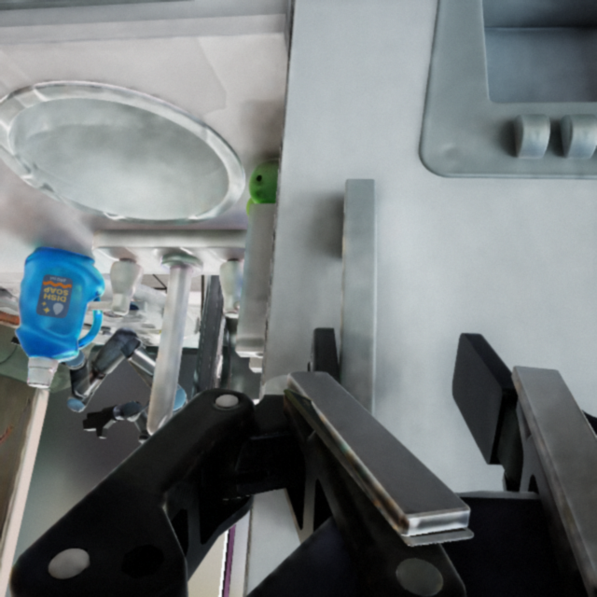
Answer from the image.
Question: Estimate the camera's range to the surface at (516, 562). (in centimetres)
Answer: 8.1

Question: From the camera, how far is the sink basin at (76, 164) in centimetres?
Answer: 42.1

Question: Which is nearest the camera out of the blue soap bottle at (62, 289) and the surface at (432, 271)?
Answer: surface at (432, 271)

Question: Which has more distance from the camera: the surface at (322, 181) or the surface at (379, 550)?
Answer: surface at (322, 181)

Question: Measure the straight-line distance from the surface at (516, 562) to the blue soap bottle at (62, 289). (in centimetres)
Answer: 48.8

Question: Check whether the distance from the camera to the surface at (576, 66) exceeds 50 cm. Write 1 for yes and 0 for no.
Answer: 0

